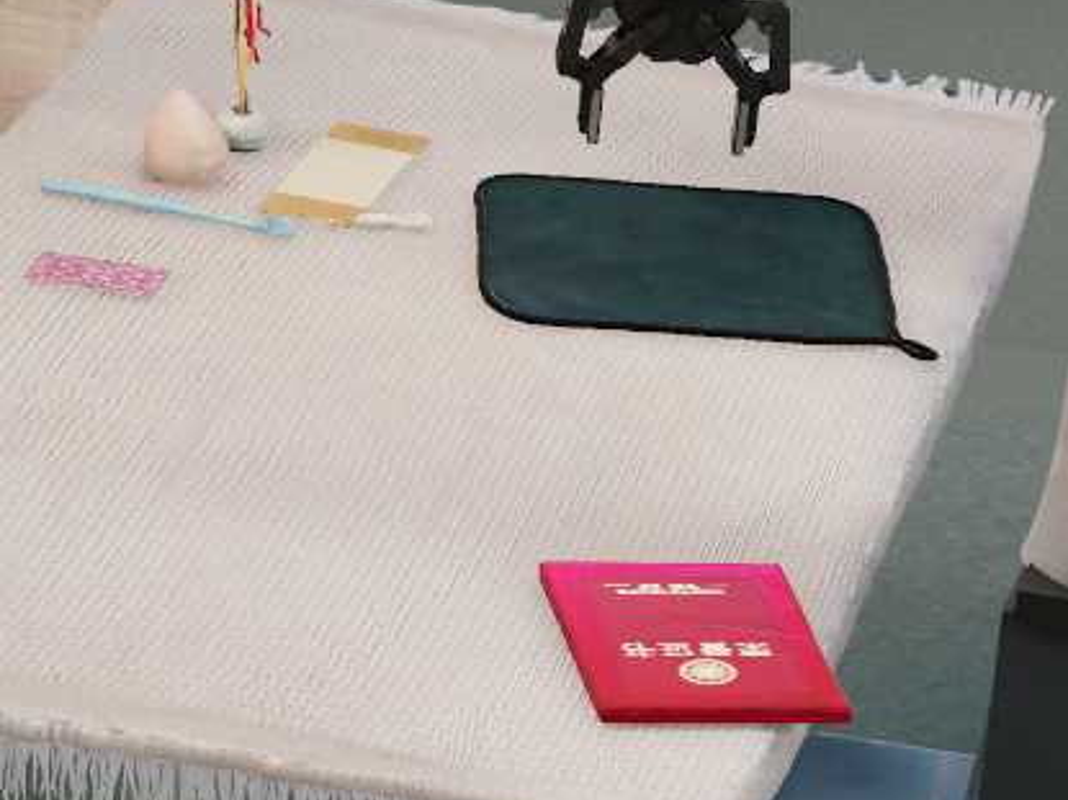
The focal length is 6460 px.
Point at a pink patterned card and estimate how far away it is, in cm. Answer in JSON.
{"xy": [60, 261], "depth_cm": 454.7}
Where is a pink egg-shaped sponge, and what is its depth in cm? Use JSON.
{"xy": [204, 158], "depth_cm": 471.4}
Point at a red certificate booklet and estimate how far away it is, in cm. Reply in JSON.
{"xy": [683, 654], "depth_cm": 402.4}
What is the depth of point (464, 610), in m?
4.076
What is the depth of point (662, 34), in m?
4.047
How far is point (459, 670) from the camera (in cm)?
399.3
